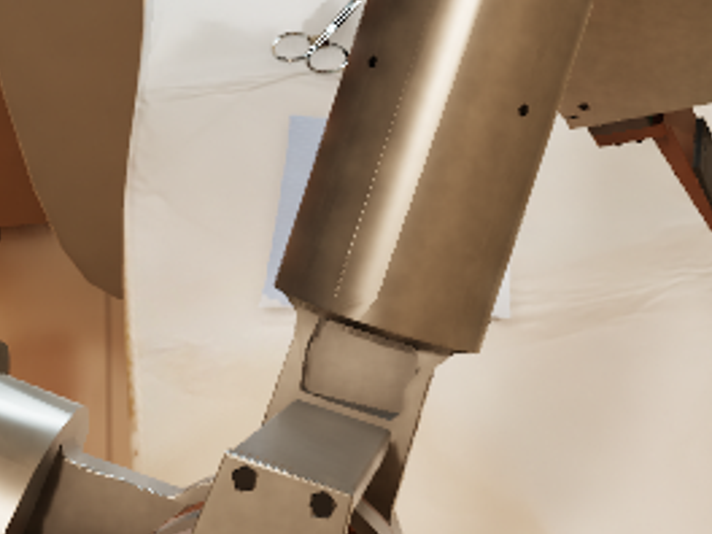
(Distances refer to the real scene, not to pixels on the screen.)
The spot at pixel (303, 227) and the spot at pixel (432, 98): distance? 50 millimetres
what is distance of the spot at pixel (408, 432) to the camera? 528 millimetres
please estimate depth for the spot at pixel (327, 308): 511 millimetres
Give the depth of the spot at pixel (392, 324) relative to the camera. 509 millimetres
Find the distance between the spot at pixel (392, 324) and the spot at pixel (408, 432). 35 millimetres
